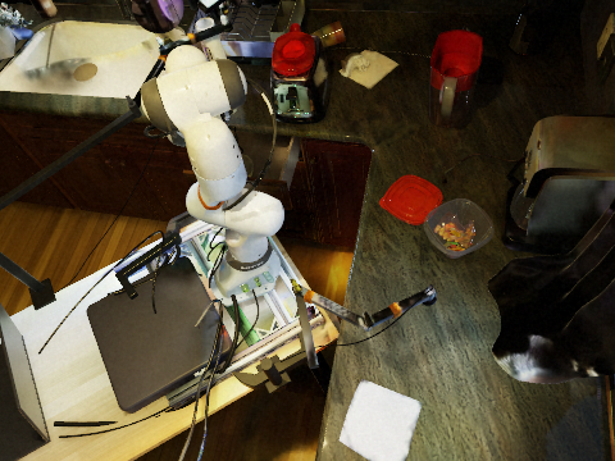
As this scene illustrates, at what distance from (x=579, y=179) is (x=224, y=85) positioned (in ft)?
2.59

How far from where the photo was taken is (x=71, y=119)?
2.02 metres

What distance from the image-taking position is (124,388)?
143.4 centimetres

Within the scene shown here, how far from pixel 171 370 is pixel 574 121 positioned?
1207 mm

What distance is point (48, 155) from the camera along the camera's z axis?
2306mm

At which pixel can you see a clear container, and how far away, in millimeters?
(458,206), 1474 millimeters

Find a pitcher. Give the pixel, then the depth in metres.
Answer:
(452, 91), 1.480 metres

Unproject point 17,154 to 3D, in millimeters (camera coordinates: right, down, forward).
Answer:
(-1310, -344, 2342)

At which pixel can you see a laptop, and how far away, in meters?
(4, 396), 1.493 meters

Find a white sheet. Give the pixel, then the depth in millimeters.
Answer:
(370,415), 1272 millimeters

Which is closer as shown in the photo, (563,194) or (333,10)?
(563,194)

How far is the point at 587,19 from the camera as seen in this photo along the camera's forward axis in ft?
5.87

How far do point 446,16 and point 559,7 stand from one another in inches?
15.24

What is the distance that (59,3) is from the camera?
2305 millimetres

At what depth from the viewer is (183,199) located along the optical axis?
7.758ft

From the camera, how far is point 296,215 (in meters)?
2.28

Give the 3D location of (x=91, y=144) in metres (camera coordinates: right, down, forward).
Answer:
(-0.607, -0.243, 1.460)

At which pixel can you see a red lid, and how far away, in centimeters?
(413, 194), 157.4 centimeters

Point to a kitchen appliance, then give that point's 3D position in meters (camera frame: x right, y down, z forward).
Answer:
(297, 92), at (-0.031, -0.440, 1.671)

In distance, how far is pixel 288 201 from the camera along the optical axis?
71.09 inches

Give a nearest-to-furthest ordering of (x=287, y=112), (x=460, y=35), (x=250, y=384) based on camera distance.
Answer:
1. (x=250, y=384)
2. (x=460, y=35)
3. (x=287, y=112)

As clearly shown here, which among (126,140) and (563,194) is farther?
(126,140)

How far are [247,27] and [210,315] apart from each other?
112.0cm
